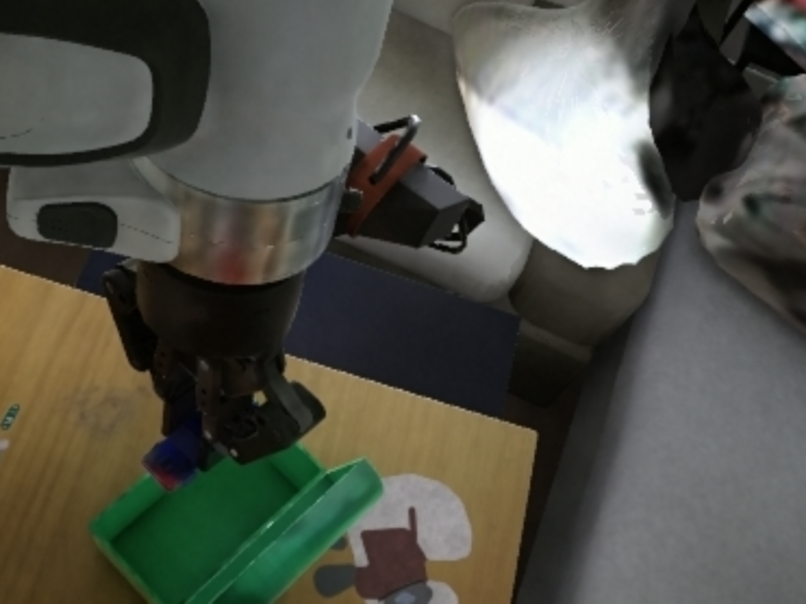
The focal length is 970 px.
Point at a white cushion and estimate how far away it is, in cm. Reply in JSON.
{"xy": [578, 194], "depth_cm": 135.1}
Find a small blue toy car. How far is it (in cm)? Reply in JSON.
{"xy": [179, 463], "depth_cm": 53.0}
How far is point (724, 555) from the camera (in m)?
1.292
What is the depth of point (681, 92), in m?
1.411
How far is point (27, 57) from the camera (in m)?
0.274
